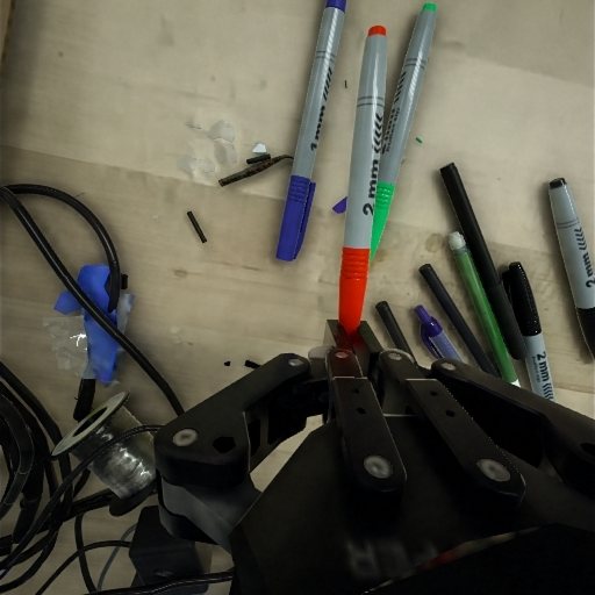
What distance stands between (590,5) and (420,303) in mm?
179

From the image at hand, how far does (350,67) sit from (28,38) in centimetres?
16.9

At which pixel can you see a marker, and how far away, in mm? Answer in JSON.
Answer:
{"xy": [363, 149], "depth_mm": 134}

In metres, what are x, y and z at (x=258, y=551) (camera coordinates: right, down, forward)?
(-0.007, 0.045, 0.057)

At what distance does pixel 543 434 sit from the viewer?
9.4cm

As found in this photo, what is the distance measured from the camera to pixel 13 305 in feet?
0.693

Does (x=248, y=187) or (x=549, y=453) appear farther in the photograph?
(x=248, y=187)

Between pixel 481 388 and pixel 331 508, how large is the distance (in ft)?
0.232

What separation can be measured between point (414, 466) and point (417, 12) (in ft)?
0.697

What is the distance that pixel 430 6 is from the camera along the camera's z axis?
0.522 feet

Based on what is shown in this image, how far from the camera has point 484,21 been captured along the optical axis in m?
0.170

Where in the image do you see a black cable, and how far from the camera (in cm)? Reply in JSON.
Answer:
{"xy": [16, 206], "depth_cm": 17.5}

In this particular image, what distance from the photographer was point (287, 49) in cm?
17.2

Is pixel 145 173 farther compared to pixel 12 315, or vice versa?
pixel 12 315

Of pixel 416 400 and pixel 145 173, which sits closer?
pixel 416 400

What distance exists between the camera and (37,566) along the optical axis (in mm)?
247

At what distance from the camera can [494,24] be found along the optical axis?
0.170 metres

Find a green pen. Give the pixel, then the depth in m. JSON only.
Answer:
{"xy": [501, 360], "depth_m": 0.221}

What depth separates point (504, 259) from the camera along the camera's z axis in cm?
20.8

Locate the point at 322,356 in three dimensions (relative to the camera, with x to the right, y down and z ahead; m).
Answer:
(0.010, 0.024, 0.133)
